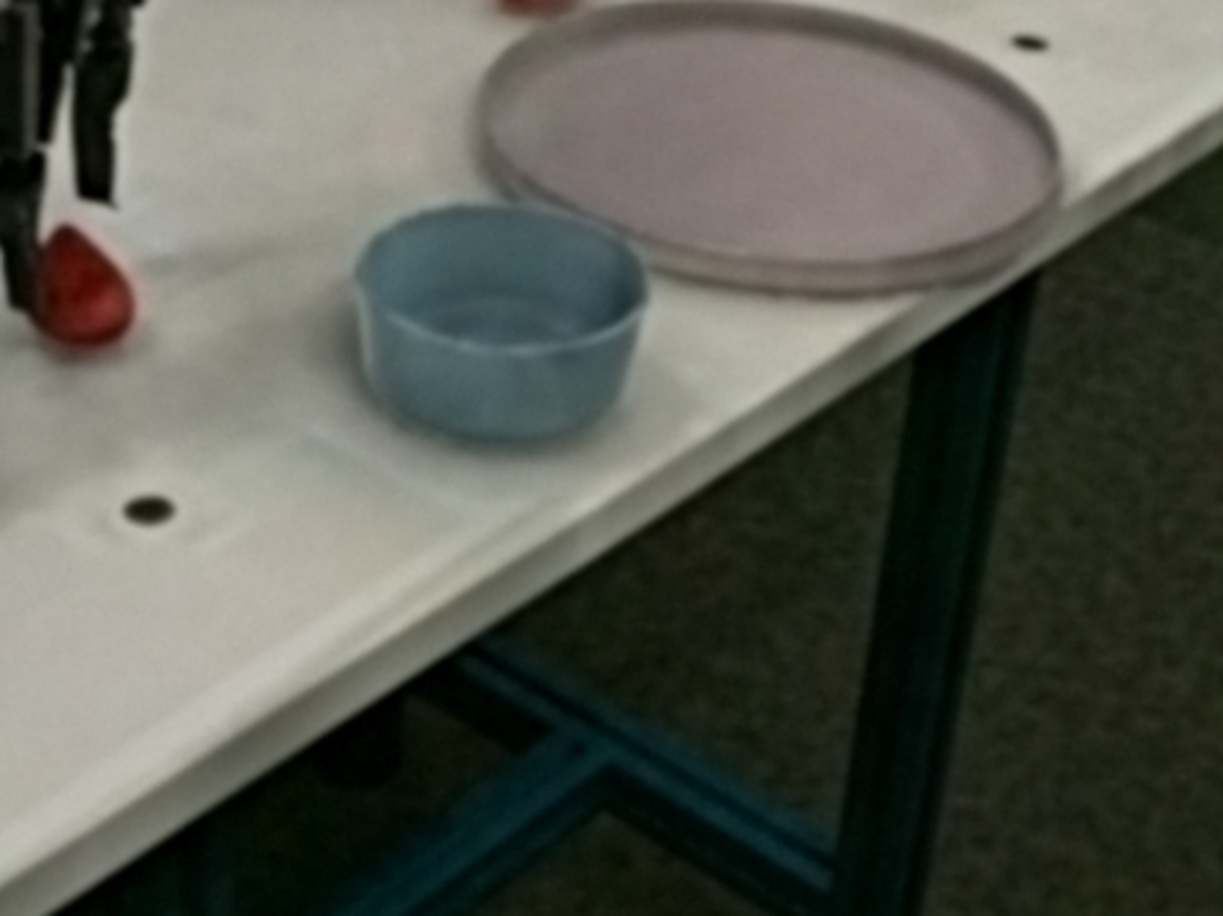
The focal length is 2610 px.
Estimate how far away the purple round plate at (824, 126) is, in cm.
119.6
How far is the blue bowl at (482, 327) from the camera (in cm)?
97.2
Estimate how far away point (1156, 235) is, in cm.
271.3
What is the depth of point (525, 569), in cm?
92.6
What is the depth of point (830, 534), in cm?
221.2
